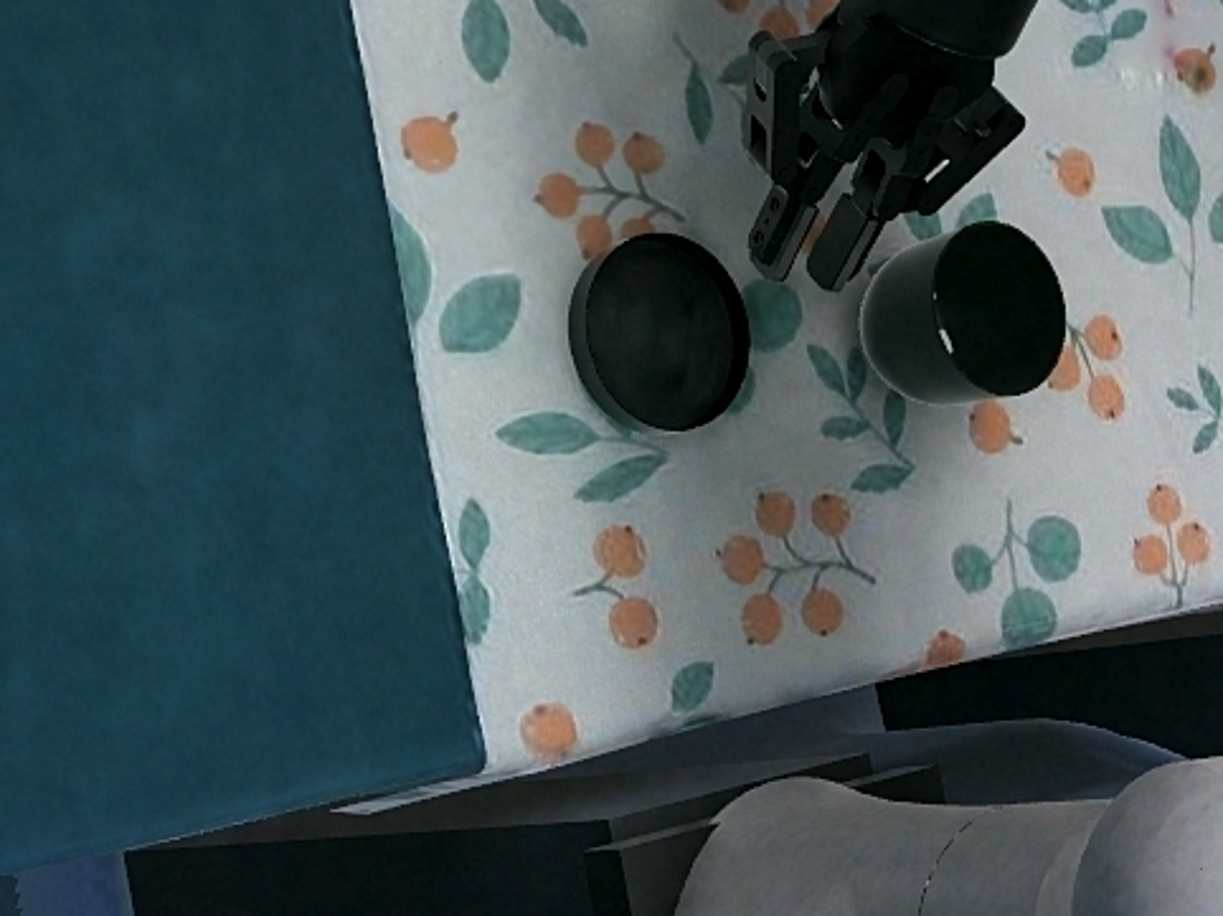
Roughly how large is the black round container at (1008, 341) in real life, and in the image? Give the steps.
True size: about 9.0 cm
Opposite edges: (865, 353), (1060, 288)
Size in pixels = sqrt((1060 - 865)^2 + (353 - 288)^2) = 206 px
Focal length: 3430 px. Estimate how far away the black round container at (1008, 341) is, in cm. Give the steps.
Distance from the camera = focal length * true size / size in pixels = 3430 * 9.0 / 206 = 149.9 cm
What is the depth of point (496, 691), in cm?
136.9
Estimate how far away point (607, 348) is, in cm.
142.5
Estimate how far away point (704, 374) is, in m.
1.454
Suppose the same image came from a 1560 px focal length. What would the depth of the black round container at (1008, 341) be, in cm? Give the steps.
Distance from the camera = focal length * true size / size in pixels = 1560 * 9.0 / 206 = 68.2 cm
